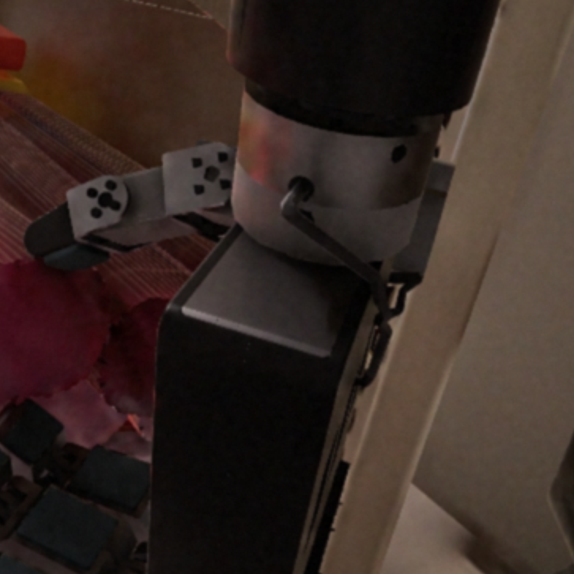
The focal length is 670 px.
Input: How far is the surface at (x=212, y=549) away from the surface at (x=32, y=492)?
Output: 0.147 m
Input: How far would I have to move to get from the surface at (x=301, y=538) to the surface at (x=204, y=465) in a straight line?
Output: 0.025 m
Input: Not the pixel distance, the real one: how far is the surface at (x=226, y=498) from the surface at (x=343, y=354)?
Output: 0.044 m
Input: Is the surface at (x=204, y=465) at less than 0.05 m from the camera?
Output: no
